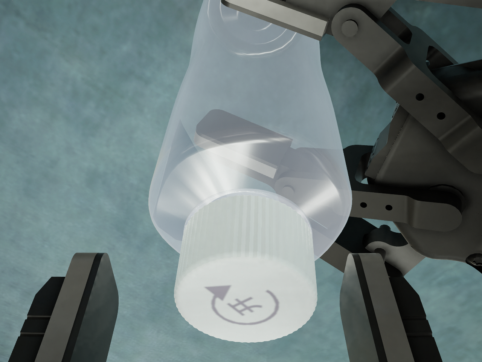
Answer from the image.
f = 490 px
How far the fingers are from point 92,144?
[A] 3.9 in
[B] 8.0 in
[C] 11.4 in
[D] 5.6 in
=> [B]
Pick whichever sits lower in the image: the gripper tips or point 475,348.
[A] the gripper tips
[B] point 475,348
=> [B]
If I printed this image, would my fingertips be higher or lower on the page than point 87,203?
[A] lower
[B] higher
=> [A]
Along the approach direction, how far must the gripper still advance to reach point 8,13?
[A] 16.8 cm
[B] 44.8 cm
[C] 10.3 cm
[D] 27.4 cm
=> [A]
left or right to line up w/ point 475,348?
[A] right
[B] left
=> [A]
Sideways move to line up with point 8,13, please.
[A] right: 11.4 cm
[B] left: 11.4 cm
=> [B]
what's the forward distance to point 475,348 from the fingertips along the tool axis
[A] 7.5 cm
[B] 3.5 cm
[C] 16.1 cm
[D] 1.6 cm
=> [C]
